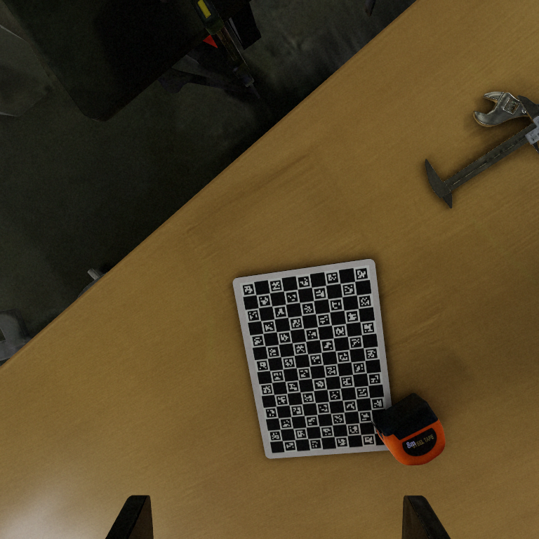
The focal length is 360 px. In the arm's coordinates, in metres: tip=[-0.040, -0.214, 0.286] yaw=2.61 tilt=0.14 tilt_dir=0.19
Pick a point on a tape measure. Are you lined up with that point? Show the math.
Tape measure: at (414, 424)
Spot straight below the gripper: (300, 275)
Gap right in the picture ≈ 0.161 m
Gap up in the picture ≈ -0.197 m
Picture right, in the arm's axes = (cos(yaw), sin(yaw)) = (cos(2.61), sin(2.61)) = (-0.862, 0.507)
Picture up, in the arm's axes = (-sin(yaw), cos(yaw)) = (-0.507, -0.862)
Move = gap right × picture right + gap up × picture up = 0.161 × (-0.862, 0.507) + (-0.197) × (-0.507, -0.862) = (-0.039, 0.251) m
Goal = tip + move = (-0.040, -0.214) + (-0.039, 0.251) = (-0.079, 0.037) m
Distance to move = √((-0.039)² + 0.251²) = 0.254 m
Lined up (within 0.02 m)? 0.254 ≥ 0.02, so no
